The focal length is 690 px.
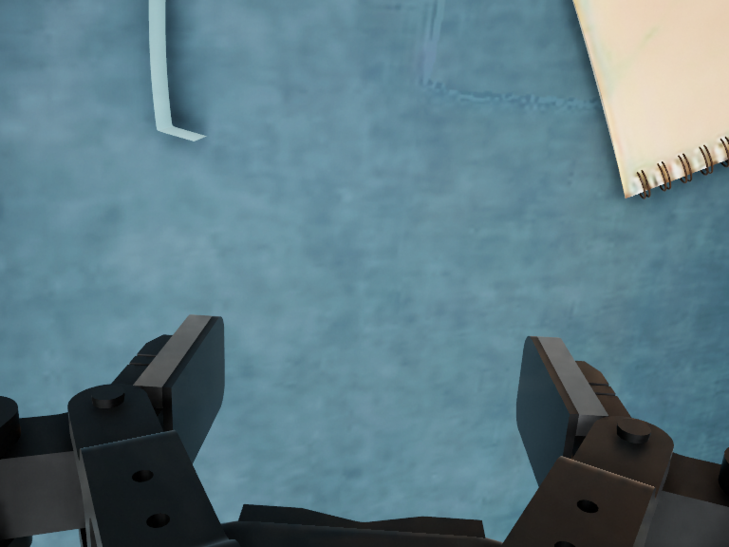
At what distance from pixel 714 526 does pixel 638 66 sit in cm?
21.4

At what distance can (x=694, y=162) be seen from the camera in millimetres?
280

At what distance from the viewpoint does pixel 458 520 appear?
8.9 cm

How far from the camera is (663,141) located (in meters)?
0.28

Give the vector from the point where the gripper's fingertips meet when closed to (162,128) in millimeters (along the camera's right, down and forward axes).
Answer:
(-84, -80, 127)

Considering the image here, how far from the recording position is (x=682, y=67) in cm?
27.0

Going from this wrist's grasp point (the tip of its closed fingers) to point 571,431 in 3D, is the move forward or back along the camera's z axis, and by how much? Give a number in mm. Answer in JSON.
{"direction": "back", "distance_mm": 38}

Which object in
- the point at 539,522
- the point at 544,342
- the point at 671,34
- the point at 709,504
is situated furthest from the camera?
the point at 671,34

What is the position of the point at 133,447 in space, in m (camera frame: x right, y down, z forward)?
(-0.030, 0.022, 0.088)

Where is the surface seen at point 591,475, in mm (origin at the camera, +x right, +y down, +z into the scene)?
(29, 26, 88)

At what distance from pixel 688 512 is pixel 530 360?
0.159ft

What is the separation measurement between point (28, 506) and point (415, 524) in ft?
0.20

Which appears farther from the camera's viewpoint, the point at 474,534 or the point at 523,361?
the point at 523,361

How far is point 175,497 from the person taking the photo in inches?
3.12

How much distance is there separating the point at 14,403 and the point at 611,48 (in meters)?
0.25

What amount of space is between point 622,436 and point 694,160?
21.0 cm

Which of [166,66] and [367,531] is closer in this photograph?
[367,531]

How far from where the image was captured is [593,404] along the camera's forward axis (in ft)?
0.39

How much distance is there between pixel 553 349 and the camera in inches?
5.54

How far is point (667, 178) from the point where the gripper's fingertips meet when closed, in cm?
18.7

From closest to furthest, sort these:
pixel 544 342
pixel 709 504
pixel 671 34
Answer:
pixel 709 504
pixel 544 342
pixel 671 34

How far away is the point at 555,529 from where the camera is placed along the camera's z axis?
77 mm

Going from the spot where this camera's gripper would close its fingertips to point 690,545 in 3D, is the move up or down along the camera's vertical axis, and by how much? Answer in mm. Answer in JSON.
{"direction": "down", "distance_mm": 20}

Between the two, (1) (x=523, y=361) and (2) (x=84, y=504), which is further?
(1) (x=523, y=361)

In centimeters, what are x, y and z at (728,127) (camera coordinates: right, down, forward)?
(14.6, -5.8, 27.6)

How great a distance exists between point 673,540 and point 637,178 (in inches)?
8.12

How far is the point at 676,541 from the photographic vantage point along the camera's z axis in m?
0.10
